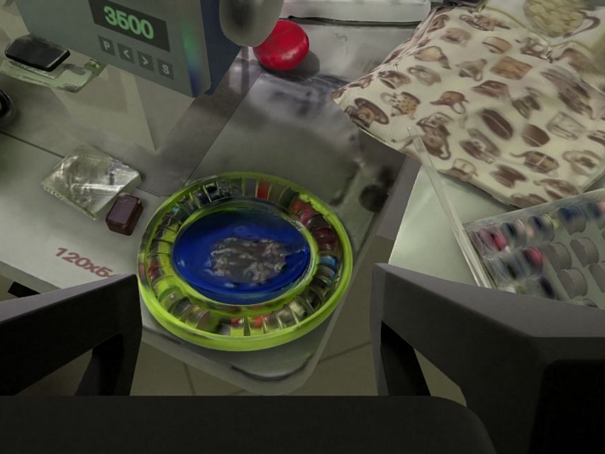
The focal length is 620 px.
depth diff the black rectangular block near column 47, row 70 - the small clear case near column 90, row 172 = -0.08 metres
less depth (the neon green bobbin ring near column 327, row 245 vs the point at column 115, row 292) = the point at column 115, row 292
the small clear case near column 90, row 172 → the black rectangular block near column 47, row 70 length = 0.10 metres
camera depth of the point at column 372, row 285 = 0.13 metres
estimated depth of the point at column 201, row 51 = 0.41 metres
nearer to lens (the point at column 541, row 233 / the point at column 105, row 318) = the point at column 105, row 318
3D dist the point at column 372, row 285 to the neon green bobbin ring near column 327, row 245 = 0.35 metres
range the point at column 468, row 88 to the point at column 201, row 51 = 0.21 metres
